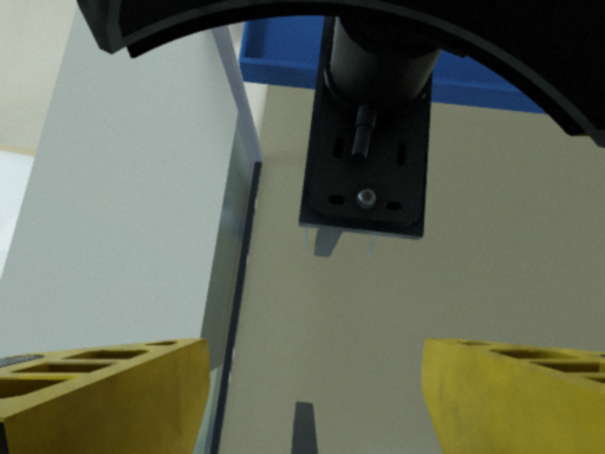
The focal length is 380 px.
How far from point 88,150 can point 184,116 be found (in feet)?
1.455

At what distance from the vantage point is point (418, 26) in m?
0.016

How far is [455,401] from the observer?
76mm

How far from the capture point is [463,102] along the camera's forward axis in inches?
20.48

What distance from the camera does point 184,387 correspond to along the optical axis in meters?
0.077

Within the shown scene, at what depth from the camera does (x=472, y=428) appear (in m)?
0.069

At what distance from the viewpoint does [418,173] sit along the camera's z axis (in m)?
0.242

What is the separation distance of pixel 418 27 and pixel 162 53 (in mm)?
963

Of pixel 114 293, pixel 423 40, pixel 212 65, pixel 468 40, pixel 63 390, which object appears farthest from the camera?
pixel 212 65

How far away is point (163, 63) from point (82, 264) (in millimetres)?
484

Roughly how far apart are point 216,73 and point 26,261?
3.083 ft

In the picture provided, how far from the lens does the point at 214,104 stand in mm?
1281

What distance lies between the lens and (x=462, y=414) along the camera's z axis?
73 mm

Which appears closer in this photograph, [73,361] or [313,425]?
[73,361]

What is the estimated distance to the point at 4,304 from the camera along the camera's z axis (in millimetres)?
481

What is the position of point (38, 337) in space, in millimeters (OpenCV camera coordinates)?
(-380, 159, 552)

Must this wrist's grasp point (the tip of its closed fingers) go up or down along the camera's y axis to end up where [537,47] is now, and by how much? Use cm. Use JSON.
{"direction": "up", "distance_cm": 4.0}

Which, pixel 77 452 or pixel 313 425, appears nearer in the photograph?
pixel 77 452

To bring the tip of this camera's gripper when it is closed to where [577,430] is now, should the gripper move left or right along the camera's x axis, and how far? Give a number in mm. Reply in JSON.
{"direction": "right", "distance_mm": 28}

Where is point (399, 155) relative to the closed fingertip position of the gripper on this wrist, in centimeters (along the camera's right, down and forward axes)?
(6.1, -8.1, 16.1)

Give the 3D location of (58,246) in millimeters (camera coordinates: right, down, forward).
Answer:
(-364, 29, 572)

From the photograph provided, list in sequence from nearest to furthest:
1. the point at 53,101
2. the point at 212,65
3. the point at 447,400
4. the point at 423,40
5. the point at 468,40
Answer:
the point at 468,40, the point at 447,400, the point at 423,40, the point at 53,101, the point at 212,65

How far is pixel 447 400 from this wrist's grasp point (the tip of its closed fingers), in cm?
3.0

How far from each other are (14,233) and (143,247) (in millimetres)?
381

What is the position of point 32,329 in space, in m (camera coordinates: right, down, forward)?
(-0.378, 0.143, 0.537)

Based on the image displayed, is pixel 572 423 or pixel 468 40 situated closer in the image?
pixel 468 40

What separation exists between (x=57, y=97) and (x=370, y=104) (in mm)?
495
